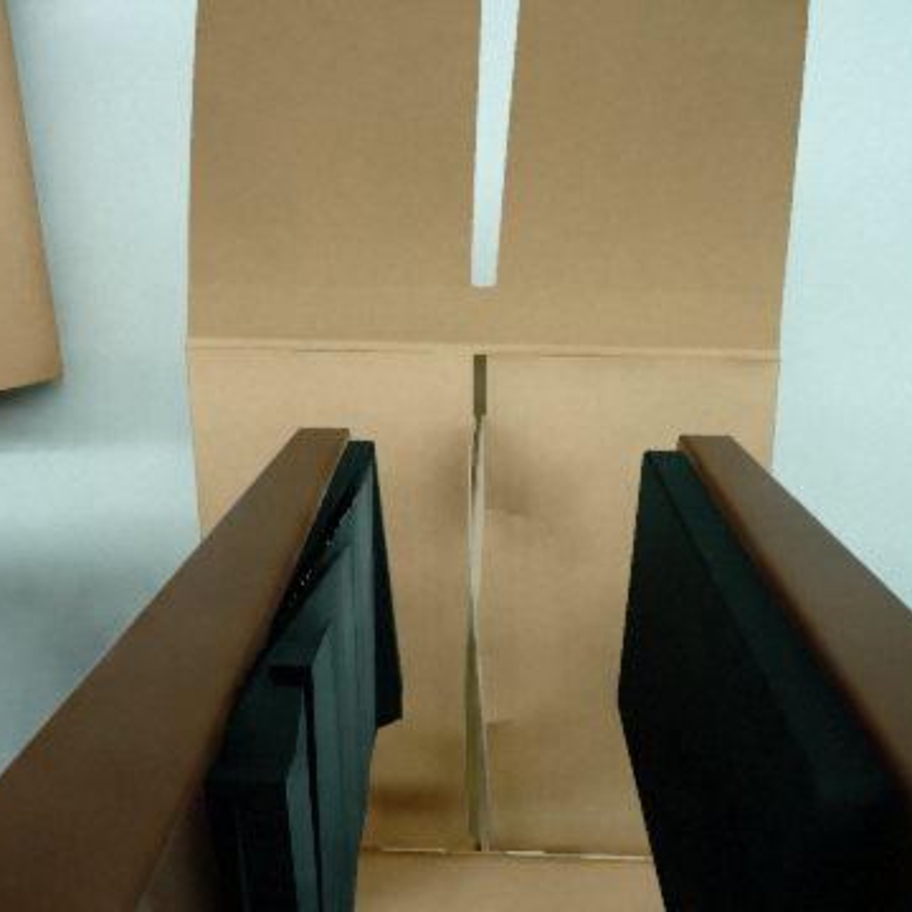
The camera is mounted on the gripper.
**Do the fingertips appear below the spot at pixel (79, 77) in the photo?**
yes

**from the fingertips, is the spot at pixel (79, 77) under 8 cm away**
no

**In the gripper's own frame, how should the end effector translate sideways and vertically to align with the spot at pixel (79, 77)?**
left by 10.3 cm, up by 4.8 cm

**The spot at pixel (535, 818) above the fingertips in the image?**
no

